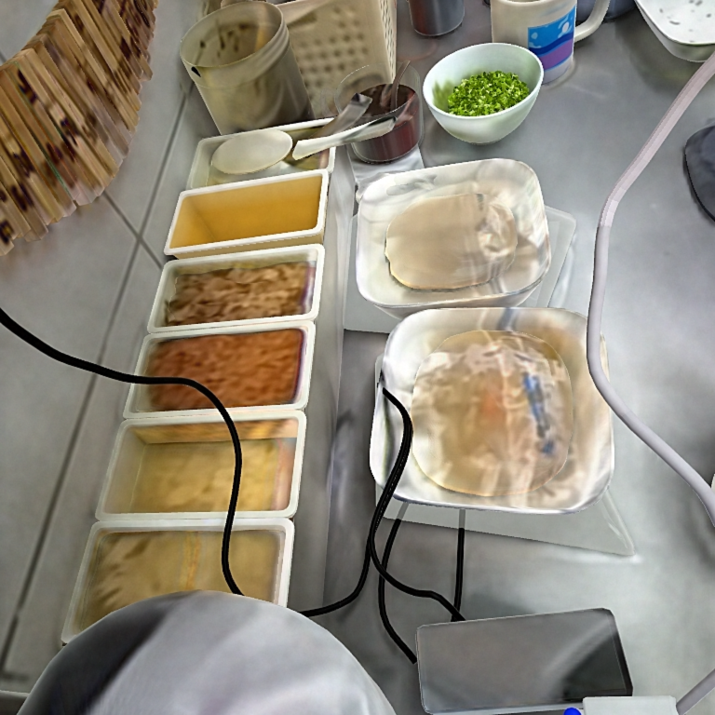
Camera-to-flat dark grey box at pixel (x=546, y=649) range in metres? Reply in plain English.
The flat dark grey box at pixel (x=546, y=649) sits about 0.316 metres away.
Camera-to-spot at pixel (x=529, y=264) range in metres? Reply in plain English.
The spot at pixel (x=529, y=264) sits about 0.464 metres away.
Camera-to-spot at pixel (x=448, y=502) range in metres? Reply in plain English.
The spot at pixel (x=448, y=502) sits about 0.382 metres away.
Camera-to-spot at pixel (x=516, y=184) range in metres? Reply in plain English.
The spot at pixel (x=516, y=184) sits about 0.508 metres away.
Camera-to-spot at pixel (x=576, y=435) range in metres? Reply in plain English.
The spot at pixel (x=576, y=435) sits about 0.393 metres away.
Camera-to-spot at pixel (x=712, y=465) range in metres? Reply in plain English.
The spot at pixel (x=712, y=465) sits about 0.402 metres away.
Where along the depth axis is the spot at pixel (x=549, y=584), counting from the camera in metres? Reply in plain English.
Looks like 0.387 metres.
